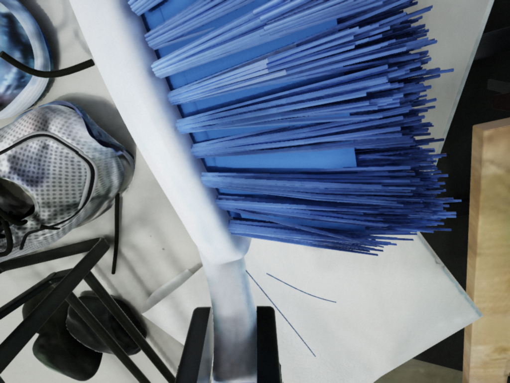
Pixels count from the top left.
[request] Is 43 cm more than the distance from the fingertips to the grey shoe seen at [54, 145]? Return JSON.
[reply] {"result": true}
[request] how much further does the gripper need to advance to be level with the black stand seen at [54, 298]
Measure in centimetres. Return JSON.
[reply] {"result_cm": 10.3}
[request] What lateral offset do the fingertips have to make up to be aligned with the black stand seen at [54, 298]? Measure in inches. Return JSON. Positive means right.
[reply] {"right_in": -6.4}
